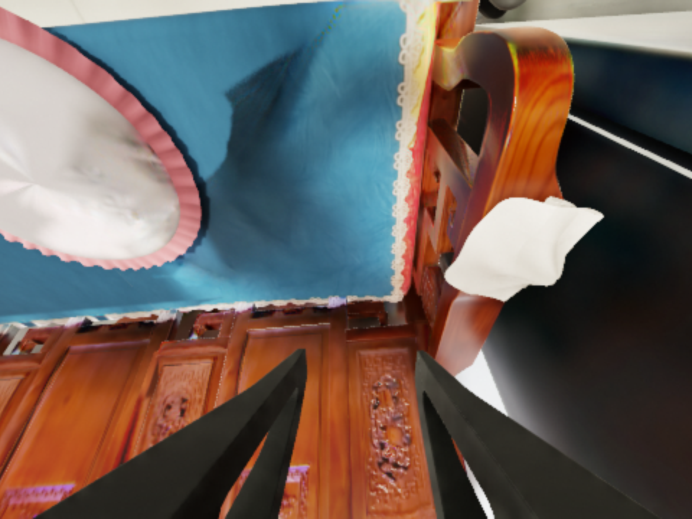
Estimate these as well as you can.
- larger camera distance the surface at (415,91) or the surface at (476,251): The surface at (415,91)
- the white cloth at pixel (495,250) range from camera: 24.3 centimeters
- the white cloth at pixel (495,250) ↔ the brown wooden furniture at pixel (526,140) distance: 9.6 centimeters
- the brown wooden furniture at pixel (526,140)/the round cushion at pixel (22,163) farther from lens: The round cushion
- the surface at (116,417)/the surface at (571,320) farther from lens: The surface at (116,417)
